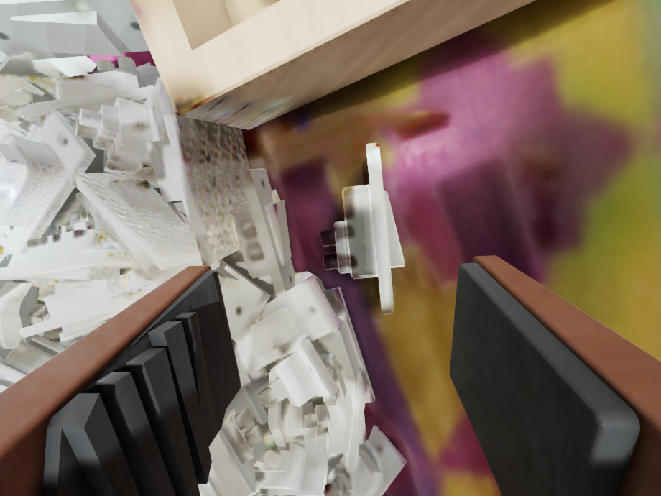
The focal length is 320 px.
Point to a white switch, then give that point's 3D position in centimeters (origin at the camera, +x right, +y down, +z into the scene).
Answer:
(373, 225), at (1.4, -0.7, 10.5)

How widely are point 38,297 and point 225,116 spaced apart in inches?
5.25

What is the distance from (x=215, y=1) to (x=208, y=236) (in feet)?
0.259

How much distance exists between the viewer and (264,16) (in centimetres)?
8.3

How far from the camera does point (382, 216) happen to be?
0.336ft

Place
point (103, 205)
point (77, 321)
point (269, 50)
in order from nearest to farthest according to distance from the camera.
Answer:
point (269, 50) < point (103, 205) < point (77, 321)

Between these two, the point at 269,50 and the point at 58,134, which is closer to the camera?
the point at 269,50

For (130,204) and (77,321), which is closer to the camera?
(130,204)

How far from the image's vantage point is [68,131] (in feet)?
0.404

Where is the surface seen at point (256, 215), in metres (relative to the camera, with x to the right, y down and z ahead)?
(-0.029, -0.012, 0.126)

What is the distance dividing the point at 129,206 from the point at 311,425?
0.117m

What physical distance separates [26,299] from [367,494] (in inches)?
7.09

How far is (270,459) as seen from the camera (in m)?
0.144

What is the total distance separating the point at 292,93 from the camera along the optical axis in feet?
0.354

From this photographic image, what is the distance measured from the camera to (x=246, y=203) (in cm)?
13.0

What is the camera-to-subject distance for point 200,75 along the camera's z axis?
0.091 m

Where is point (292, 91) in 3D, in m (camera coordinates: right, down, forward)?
(-0.012, -0.051, 0.107)

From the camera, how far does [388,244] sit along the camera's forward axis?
0.104m
